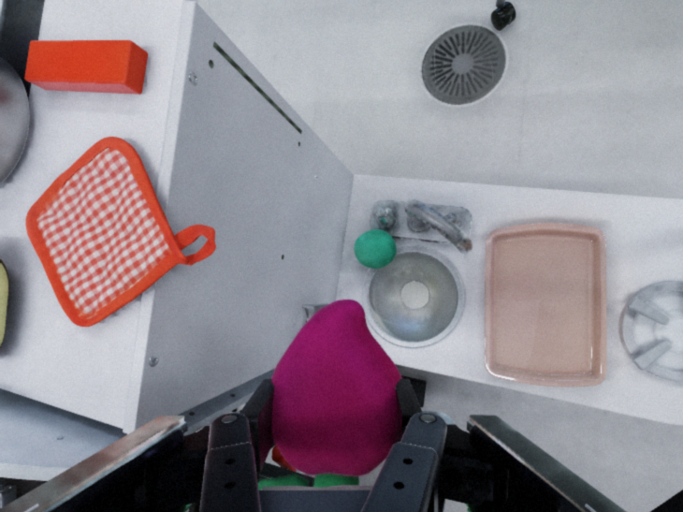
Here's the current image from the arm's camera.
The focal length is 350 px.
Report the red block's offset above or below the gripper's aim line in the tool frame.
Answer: up: 18.4 cm
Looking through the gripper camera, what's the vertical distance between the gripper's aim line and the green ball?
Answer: up: 5.5 cm
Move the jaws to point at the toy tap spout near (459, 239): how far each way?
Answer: right: 12.5 cm and up: 7.6 cm
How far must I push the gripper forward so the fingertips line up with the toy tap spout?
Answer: 24.6 cm
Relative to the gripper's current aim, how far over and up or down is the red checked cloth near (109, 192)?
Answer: left: 15.8 cm and up: 10.5 cm
